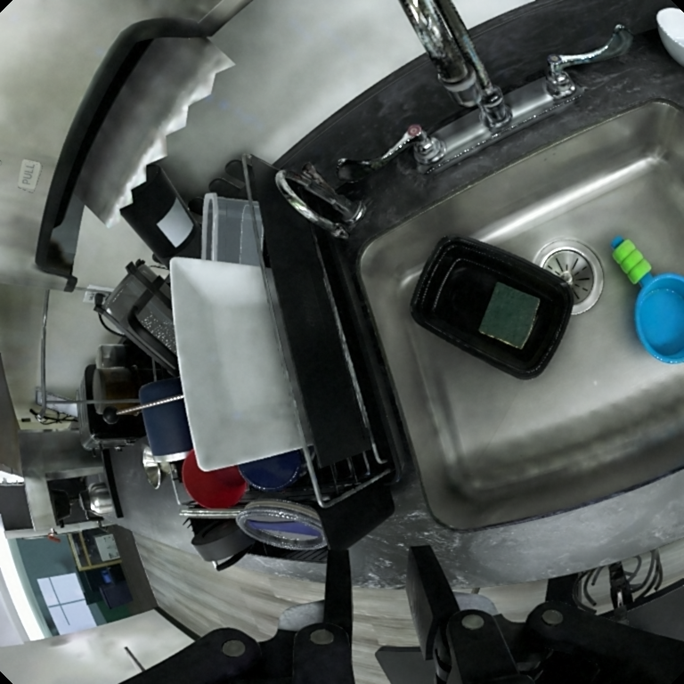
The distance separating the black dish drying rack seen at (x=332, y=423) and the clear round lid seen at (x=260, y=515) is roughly 11 centimetres.
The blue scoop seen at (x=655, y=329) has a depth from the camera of 31 centimetres.
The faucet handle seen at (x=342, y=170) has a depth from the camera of 34 centimetres.
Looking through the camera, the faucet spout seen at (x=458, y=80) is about 14 centimetres away.
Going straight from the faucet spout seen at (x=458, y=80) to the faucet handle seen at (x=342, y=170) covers 21 centimetres.
